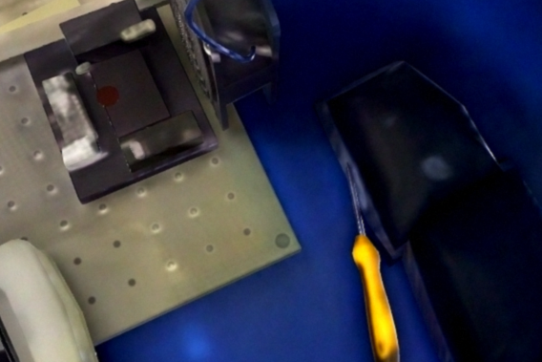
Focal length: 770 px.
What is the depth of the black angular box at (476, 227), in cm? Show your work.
Physical size ≈ 9.3 cm
Opposite edges: (403, 265), (534, 197)
Apparent size = sqrt((534 - 403)^2 + (265 - 197)^2) = 148 px
Depth = focal length * physical size / apparent size = 770 * 9.3 / 148 = 48.4 cm
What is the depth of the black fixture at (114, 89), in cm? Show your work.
Physical size ≈ 11.6 cm
Opposite edges: (83, 14), (151, 176)
Apparent size = sqrt((151 - 83)^2 + (176 - 14)^2) = 176 px
Depth = focal length * physical size / apparent size = 770 * 11.6 / 176 = 50.8 cm
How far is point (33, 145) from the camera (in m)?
0.498
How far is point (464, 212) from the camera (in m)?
0.480
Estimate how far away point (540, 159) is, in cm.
52.6
